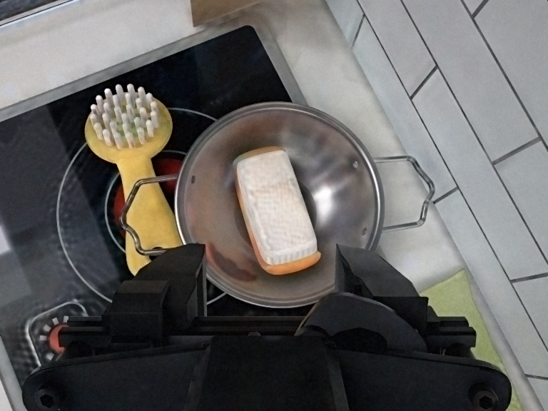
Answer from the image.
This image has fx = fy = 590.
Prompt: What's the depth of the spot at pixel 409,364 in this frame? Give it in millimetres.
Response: 121 mm

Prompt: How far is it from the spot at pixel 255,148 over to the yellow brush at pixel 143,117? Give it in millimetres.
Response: 57 mm

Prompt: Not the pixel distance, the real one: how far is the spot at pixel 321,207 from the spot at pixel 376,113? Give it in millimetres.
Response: 64 mm

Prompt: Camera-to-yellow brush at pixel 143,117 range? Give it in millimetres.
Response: 290 mm

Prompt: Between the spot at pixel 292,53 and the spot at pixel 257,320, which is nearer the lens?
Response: the spot at pixel 257,320

